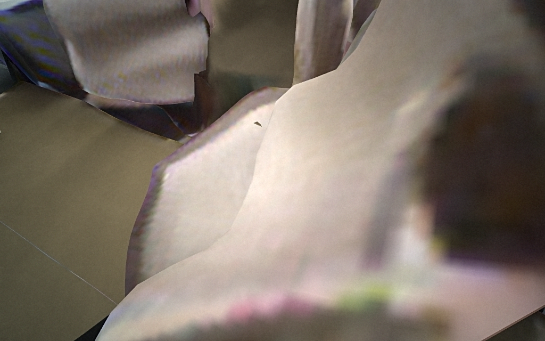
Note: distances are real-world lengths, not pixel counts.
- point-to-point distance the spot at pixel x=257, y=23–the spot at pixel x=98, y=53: 10.8 cm
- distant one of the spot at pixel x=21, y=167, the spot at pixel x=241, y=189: The spot at pixel x=21, y=167
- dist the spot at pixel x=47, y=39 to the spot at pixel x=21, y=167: 10.9 cm
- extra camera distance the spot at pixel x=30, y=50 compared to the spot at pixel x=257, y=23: 4.5 cm
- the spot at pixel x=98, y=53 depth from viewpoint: 24.2 cm
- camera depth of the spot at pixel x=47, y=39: 28.9 cm
